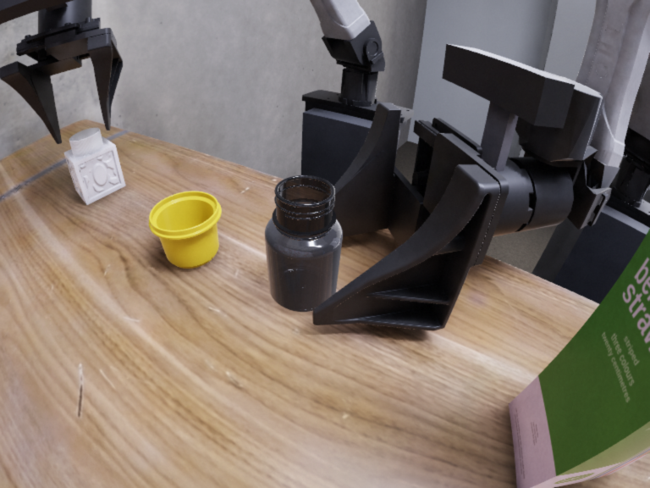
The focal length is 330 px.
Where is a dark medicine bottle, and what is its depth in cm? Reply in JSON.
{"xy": [309, 253], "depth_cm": 17.9}
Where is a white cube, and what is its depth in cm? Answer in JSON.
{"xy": [97, 178], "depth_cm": 29.4}
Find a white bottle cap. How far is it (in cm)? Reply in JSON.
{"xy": [94, 139], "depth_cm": 27.8}
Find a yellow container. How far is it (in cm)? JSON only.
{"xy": [188, 225], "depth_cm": 25.9}
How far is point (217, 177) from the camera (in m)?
0.35
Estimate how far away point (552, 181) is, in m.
0.20
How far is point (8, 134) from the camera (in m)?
0.41
